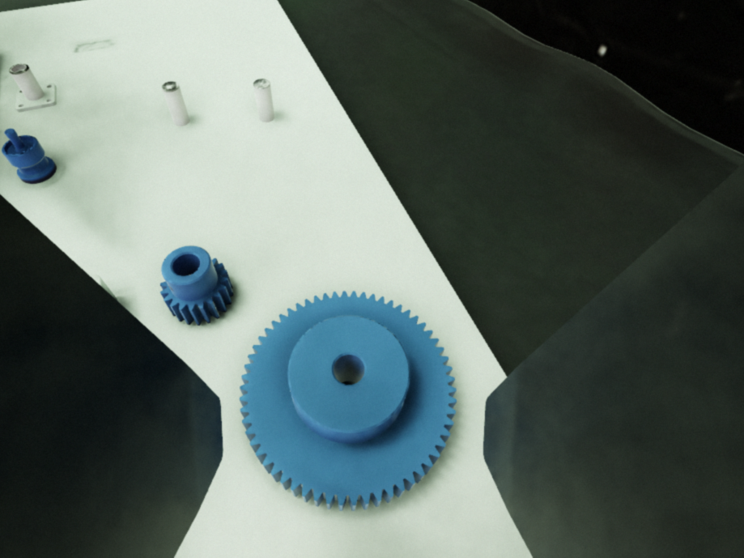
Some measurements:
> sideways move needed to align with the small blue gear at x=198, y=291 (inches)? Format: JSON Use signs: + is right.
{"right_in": -1.9}
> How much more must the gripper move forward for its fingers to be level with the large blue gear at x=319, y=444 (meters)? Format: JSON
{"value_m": 0.035}
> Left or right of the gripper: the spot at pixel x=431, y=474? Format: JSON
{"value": "right"}
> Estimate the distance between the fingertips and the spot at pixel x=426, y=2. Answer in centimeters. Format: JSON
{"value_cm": 30.3}
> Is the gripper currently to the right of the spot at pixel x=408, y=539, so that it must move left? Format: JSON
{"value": false}
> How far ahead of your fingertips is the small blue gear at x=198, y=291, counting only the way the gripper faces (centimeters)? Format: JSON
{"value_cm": 6.3}
